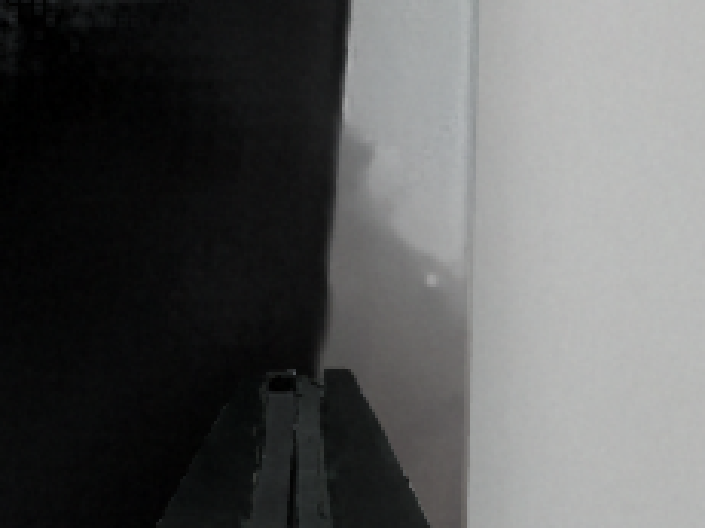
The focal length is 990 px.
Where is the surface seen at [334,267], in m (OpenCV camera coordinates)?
(-0.002, 0.000, 0.110)

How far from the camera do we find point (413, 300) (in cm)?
11.0

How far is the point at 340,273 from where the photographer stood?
0.362 ft

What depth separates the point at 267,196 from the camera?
112 millimetres

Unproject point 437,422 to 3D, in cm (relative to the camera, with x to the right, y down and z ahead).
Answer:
(0.9, 1.6, 10.6)

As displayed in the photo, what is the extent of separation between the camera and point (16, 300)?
10.7 centimetres

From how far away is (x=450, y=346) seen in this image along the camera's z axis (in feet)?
0.357

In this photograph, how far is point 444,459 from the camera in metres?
0.105

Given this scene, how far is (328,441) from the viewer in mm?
81

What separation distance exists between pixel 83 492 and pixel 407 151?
51mm

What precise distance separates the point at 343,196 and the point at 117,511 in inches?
1.60

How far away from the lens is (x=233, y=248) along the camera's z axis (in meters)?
0.110

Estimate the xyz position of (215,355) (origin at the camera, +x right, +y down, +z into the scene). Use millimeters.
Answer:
(-15, 9, 107)

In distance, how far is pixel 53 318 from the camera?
0.349 feet
